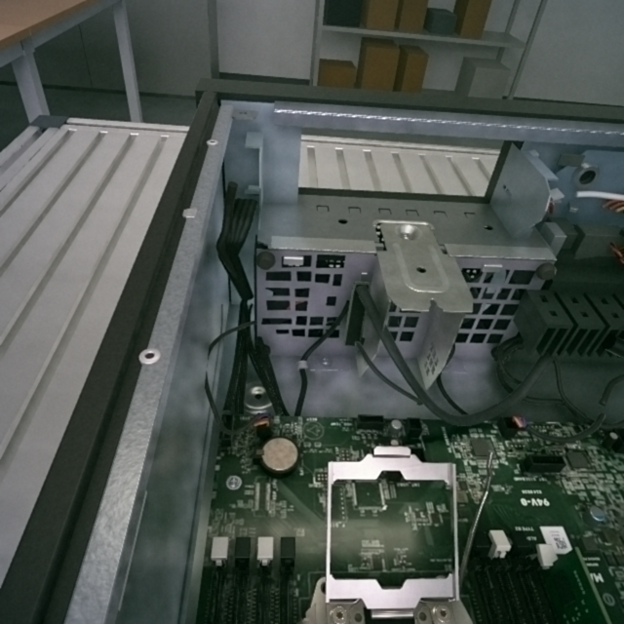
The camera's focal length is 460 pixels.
Less than 0.77m between the lens and the surface at [567, 191]? (Y/N)
Y
Estimate the distance that separates the surface at [271, 620] and the surface at [476, 586].
Around 0.097m, point to point.
How far does the surface at [22, 174] lie from the point of view of this shot?
It's 0.519m away.
Find which of the surface at [412, 361] and the surface at [183, 412] lies farther from the camera.
The more distant is the surface at [412, 361].
Work out which of the surface at [171, 575] and the surface at [476, 586] is closer to the camera.
It looks like the surface at [171, 575] is nearer.
